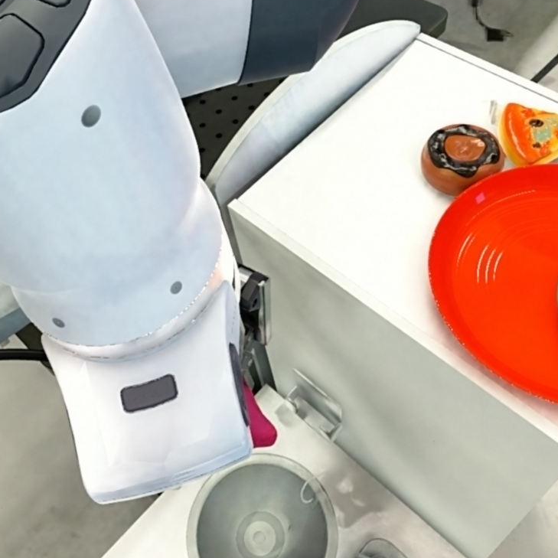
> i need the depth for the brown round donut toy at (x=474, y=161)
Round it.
It's about 49cm away.
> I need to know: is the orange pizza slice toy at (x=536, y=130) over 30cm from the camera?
yes
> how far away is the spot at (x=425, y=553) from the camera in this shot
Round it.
Maybe 74cm.
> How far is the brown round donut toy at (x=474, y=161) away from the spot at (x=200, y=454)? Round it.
About 33cm, straight-line.
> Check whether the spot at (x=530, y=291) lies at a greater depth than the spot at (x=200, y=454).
yes
